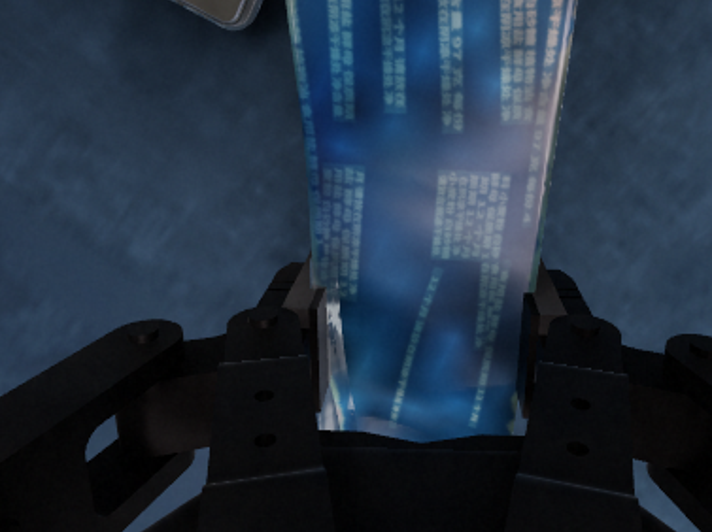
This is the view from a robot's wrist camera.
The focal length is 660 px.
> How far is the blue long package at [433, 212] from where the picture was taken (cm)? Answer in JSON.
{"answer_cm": 12.2}
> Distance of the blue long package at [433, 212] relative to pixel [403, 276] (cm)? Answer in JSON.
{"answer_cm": 1.4}
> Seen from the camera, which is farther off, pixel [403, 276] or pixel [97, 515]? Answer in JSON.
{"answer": "pixel [403, 276]"}
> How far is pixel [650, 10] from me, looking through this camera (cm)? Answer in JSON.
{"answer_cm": 20.4}
